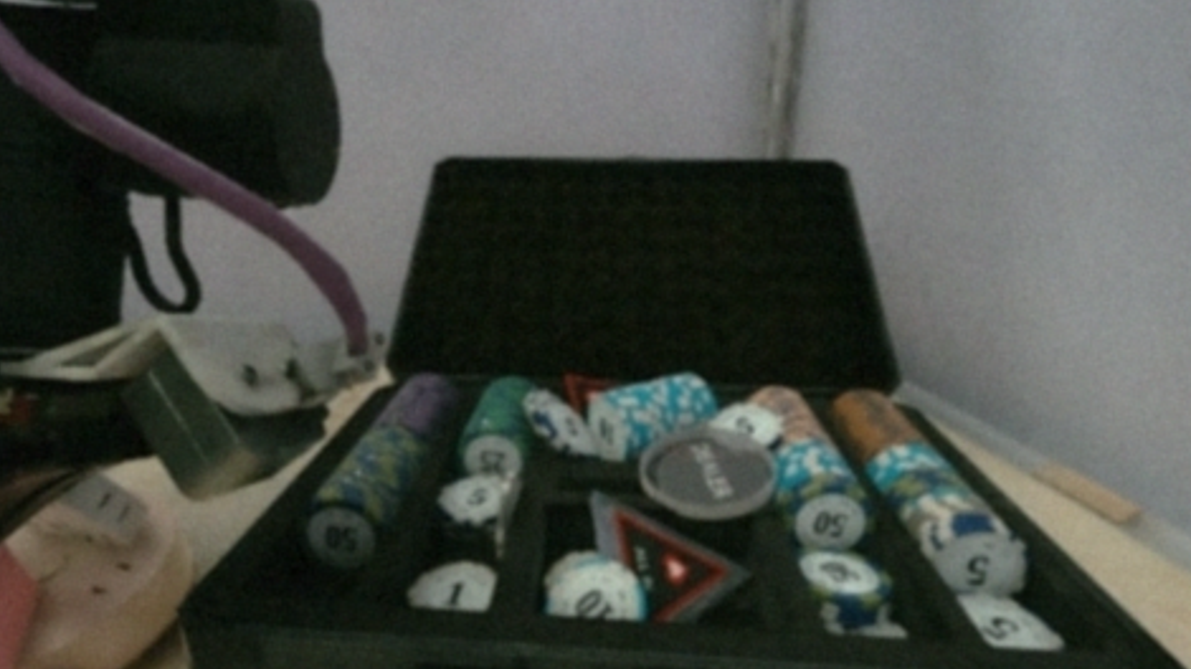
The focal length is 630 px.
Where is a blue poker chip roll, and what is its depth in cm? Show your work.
Location: (619, 411)
Edge pixels: (593, 433), (714, 404)
Size in pixels = √((714 - 593)² + (433 - 404)²) = 124 px
True size ≈ 6.7 cm
Depth = focal length × true size / size in pixels = 630 × 6.7 / 124 = 34.0 cm
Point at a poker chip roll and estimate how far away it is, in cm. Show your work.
Location: (366, 475)
Edge pixels: (316, 566), (401, 425)
Size in pixels = √((401 - 316)² + (566 - 425)²) = 165 px
True size ≈ 7.5 cm
Depth = focal length × true size / size in pixels = 630 × 7.5 / 165 = 28.6 cm
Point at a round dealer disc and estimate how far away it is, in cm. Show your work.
Location: (703, 482)
Edge pixels: (641, 472), (775, 472)
Size in pixels = 775 - 641 = 134 px
True size ≈ 6.1 cm
Depth = focal length × true size / size in pixels = 630 × 6.1 / 134 = 28.7 cm
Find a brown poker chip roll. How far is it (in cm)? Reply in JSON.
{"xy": [875, 424], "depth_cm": 33.2}
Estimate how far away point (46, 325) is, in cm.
19.7
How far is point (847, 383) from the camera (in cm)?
40.5
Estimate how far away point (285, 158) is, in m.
0.198
